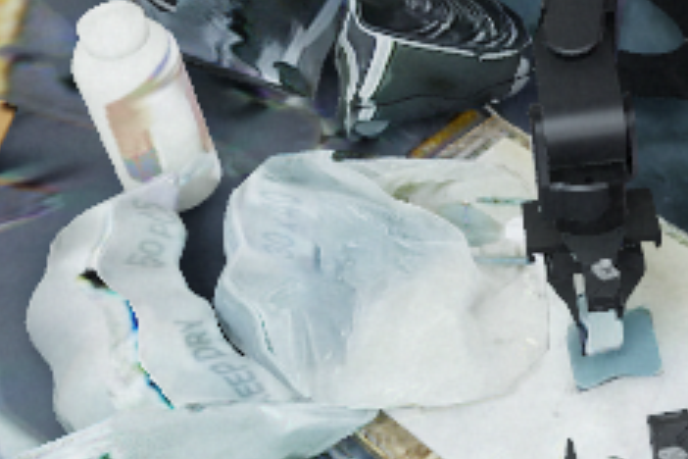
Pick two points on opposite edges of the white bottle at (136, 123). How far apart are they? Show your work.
Real span ≈ 9.0 cm
Opposite edges: (100, 137), (196, 102)
Span in pixels = sqrt((196 - 100)^2 + (137 - 102)^2) = 102 px
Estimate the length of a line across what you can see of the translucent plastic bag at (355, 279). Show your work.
Real span ≈ 26.8 cm
Opposite edges: (223, 270), (546, 294)
Span in pixels = sqrt((546 - 223)^2 + (294 - 270)^2) = 324 px
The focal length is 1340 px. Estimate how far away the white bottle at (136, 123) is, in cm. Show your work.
Depth = focal length * real span / span in pixels = 1340 * 9.0 / 102 = 118.2 cm
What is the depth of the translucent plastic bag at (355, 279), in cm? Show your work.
Depth = focal length * real span / span in pixels = 1340 * 26.8 / 324 = 110.8 cm
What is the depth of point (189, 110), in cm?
119.5
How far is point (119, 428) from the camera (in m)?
1.011
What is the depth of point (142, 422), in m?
1.007
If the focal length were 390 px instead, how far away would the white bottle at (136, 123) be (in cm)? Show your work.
Depth = focal length * real span / span in pixels = 390 * 9.0 / 102 = 34.4 cm
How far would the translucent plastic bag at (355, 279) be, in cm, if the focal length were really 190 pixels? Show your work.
Depth = focal length * real span / span in pixels = 190 * 26.8 / 324 = 15.7 cm
